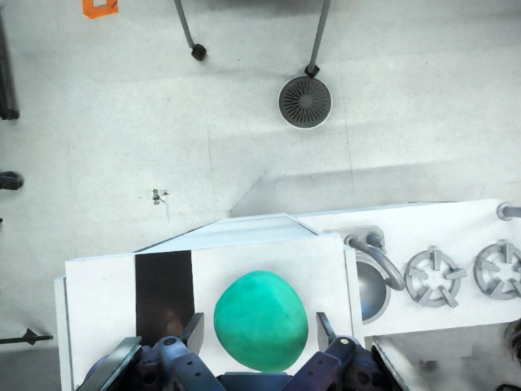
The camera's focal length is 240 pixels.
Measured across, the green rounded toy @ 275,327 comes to six centimetres.
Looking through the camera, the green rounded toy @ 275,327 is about fourteen centimetres away.
